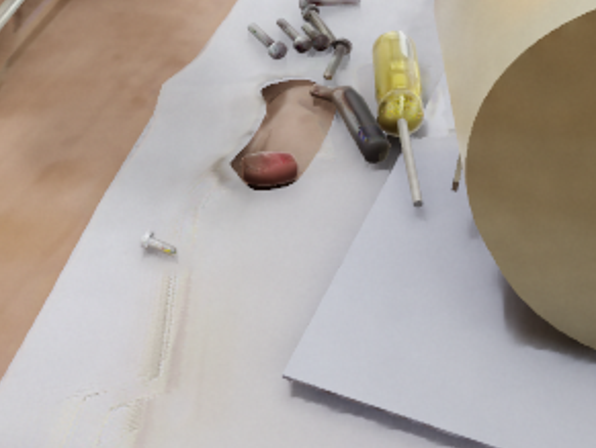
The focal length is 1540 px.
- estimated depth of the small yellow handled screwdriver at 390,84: 519 millimeters
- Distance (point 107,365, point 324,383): 63 millimeters
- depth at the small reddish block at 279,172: 501 millimeters
